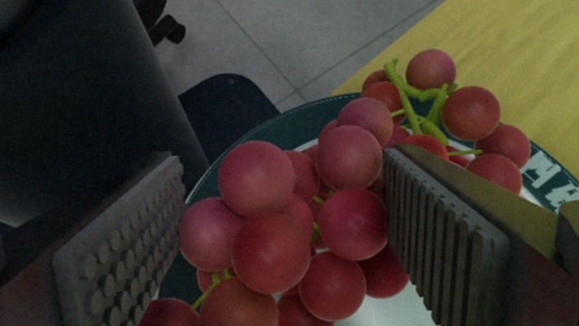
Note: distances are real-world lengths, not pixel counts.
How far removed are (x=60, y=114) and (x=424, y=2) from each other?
1.238 m

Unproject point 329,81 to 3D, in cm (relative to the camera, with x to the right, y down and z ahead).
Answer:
(10.9, -22.2, 109.9)

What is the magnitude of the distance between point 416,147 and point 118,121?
0.545 ft

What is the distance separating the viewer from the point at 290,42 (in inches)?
45.24

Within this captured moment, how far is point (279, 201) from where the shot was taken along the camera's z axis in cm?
9.2

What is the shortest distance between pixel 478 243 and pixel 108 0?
0.184 meters

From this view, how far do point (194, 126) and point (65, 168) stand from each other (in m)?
0.573

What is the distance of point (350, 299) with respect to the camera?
3.89 inches

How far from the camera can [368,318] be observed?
17.4cm

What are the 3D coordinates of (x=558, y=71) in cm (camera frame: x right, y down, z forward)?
(15.4, -5.2, 23.0)

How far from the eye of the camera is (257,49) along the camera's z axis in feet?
3.737

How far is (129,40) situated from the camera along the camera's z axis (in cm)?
20.2

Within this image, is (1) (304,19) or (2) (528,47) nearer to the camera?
(2) (528,47)

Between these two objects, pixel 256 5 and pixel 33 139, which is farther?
pixel 256 5

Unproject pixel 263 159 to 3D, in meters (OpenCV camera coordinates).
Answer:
(-0.006, -0.001, 0.090)

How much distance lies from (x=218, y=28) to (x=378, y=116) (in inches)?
44.66

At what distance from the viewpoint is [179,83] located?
1.096 meters

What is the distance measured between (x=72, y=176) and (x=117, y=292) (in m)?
0.171

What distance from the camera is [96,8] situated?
0.169 meters

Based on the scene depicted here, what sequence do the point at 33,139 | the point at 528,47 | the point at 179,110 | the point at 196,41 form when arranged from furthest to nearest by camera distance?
the point at 196,41
the point at 179,110
the point at 528,47
the point at 33,139

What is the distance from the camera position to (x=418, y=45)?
23.7cm

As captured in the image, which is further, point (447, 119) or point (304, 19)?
point (304, 19)

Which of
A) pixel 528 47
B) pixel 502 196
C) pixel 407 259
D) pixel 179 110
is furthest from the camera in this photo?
pixel 179 110
